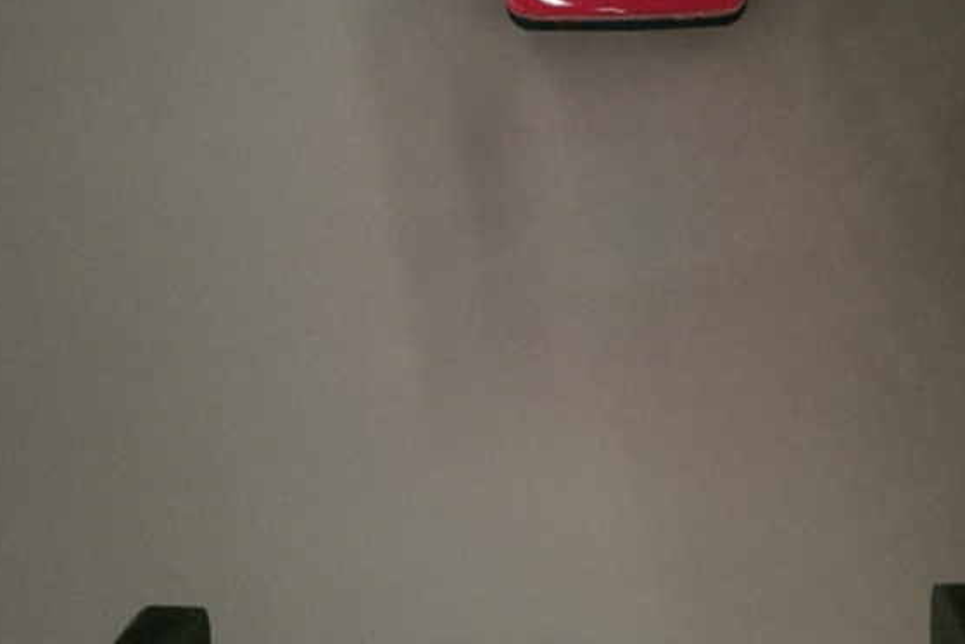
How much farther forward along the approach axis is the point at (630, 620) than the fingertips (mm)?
102 mm in the pointing direction.
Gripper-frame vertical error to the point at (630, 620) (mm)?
For the arm to point straight at the point at (630, 620), its up/down shift in gripper coordinates is 50 mm down.
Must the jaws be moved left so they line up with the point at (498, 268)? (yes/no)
yes
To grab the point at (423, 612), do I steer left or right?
Left, as far as I can tell.
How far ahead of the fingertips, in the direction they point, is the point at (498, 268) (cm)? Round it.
Around 10 cm forward.
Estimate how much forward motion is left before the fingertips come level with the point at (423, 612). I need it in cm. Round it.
Approximately 10 cm.
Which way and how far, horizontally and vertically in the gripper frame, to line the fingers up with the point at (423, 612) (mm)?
Move the gripper 38 mm left and 48 mm down.
